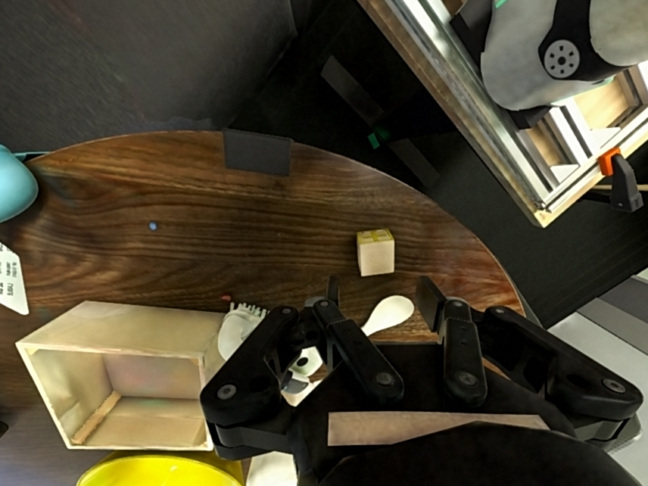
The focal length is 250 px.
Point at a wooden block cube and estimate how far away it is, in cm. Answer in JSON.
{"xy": [379, 252], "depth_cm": 21.0}
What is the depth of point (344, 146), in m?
1.10
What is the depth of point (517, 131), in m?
0.40
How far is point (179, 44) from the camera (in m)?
0.65
